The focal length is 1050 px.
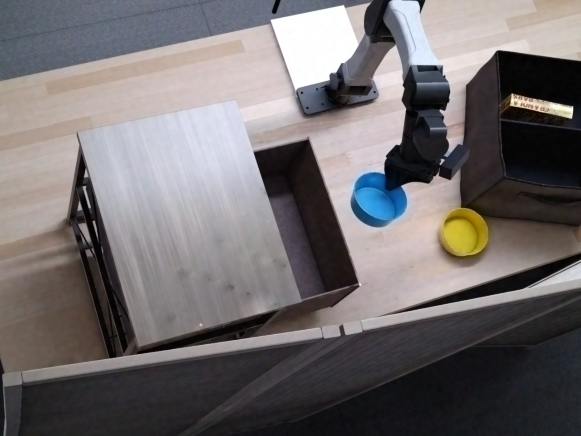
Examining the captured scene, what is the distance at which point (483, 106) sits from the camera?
249.8 centimetres

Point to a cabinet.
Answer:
(192, 224)

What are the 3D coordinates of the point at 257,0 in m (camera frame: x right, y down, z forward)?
(-0.109, -0.721, 3.462)

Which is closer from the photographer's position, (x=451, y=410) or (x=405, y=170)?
(x=405, y=170)

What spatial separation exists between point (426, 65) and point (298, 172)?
45.4cm

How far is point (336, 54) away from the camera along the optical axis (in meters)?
2.566

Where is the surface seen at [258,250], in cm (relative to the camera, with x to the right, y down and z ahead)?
(-5.8, 5.8, 188.1)

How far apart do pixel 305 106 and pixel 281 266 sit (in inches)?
27.75

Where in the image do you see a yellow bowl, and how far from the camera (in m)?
(455, 229), 2.518 m

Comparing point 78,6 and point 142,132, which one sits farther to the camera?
point 78,6

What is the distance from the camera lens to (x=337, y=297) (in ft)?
7.364

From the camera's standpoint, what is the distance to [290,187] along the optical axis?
7.880 feet

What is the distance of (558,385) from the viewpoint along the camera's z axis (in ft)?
10.916

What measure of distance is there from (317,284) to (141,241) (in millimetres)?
618

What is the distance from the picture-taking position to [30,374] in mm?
1187

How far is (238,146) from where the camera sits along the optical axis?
76.09 inches

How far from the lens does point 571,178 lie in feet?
8.651

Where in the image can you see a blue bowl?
(369, 188)

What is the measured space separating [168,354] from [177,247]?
62.4 cm

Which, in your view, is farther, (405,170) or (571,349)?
(571,349)
